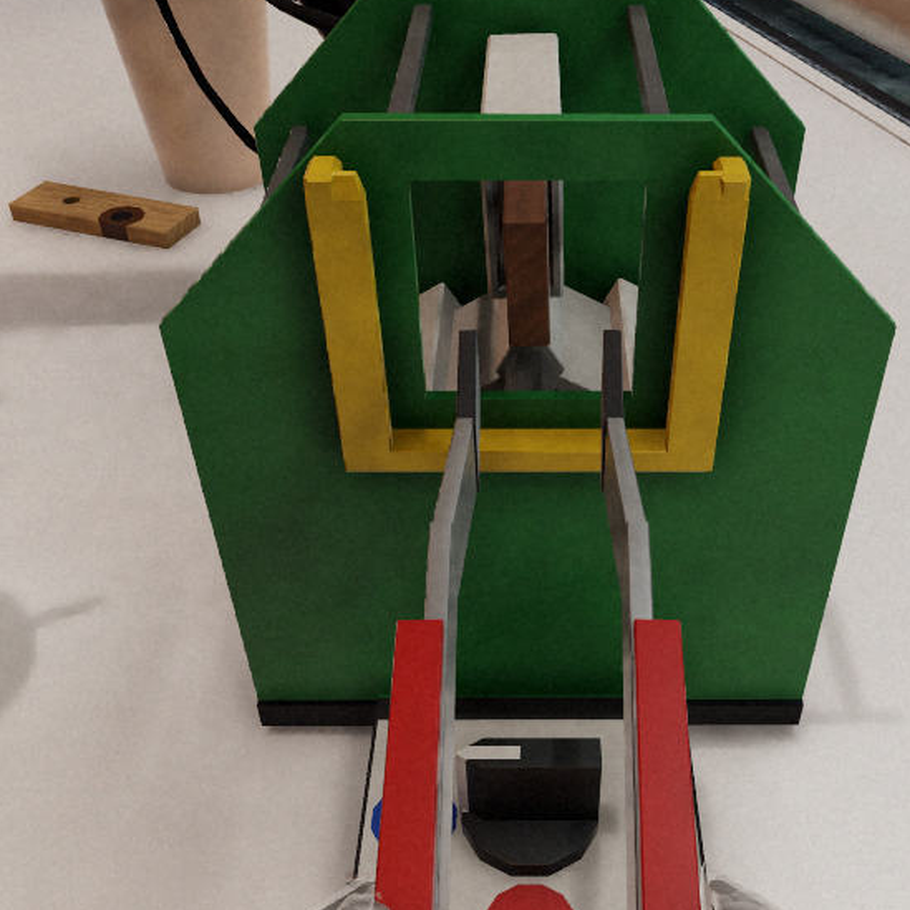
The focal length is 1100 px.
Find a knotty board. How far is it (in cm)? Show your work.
Position in the image: (123, 212)
Edges: (15, 199), (193, 230)
Size in the image = sqrt((193 - 15)**2 + (230 - 199)**2) = 181 px
Real size ~ 8.3 cm
Distance = focal length * real size / size in the image = 1100 * 8.3 / 181 = 50.4 cm
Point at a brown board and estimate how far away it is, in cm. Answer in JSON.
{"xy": [531, 309], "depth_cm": 20.7}
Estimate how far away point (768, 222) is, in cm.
18.9
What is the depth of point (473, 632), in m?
0.258
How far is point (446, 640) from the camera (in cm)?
13.0
